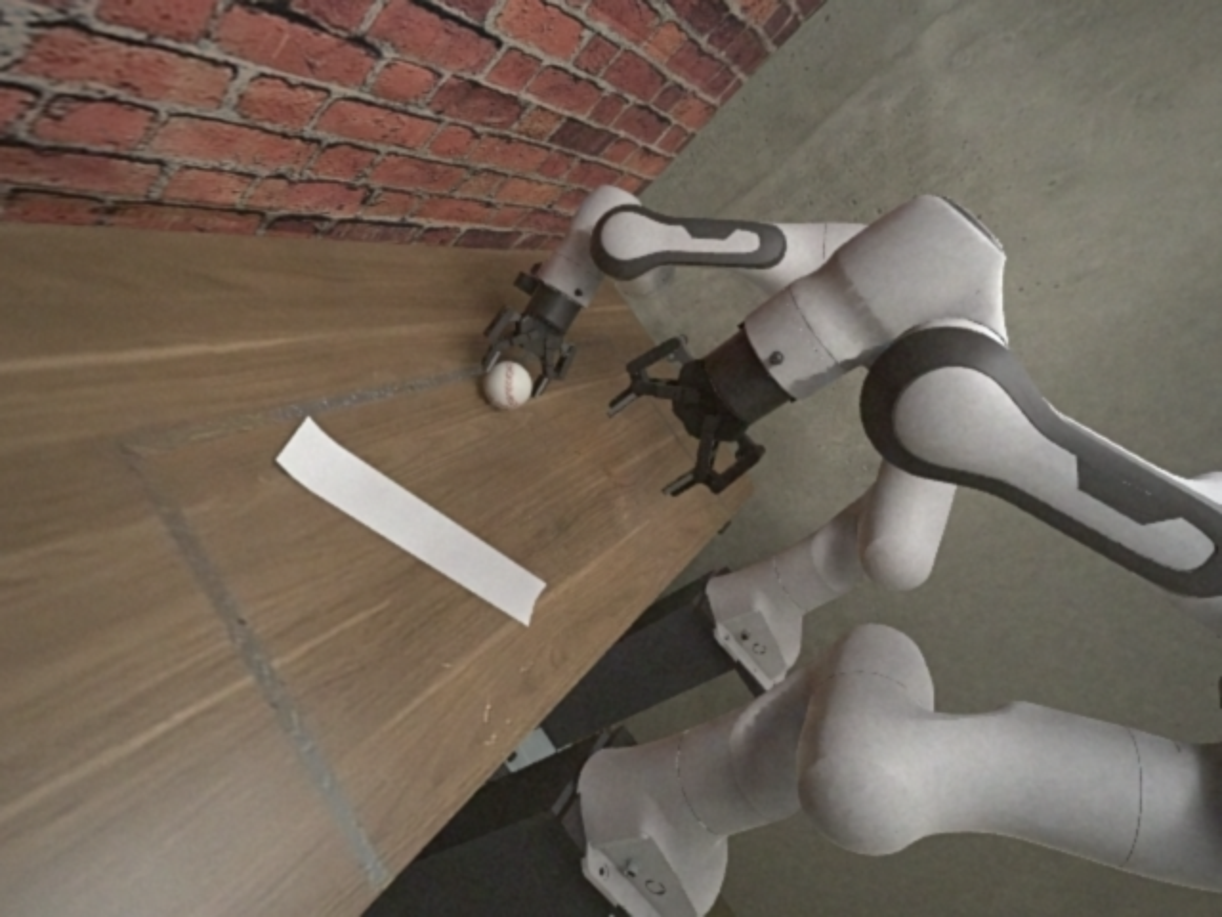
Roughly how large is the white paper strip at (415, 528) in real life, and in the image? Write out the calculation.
Actual size ~ 36.2 cm
Edges: (290, 440), (532, 610)
Size in the image = sqrt((532 - 290)**2 + (610 - 440)**2) = 296 px
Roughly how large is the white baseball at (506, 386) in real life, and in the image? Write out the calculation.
Actual size ~ 7.2 cm
Edges: (506, 361), (506, 408)
Size in the image = 408 - 361 = 47 px
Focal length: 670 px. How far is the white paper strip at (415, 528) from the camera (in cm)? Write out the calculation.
Distance = focal length * actual size / size in the image = 670 * 36.2 / 296 = 81.9 cm
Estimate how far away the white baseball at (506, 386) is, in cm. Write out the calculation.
Distance = focal length * actual size / size in the image = 670 * 7.2 / 47 = 102.6 cm
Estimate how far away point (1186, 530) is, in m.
0.405
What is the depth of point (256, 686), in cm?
59.3
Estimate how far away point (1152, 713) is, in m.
1.405
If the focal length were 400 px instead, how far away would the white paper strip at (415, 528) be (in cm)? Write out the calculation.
Distance = focal length * actual size / size in the image = 400 * 36.2 / 296 = 48.9 cm
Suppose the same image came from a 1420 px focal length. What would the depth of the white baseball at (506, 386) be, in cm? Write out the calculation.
Distance = focal length * actual size / size in the image = 1420 * 7.2 / 47 = 217.5 cm
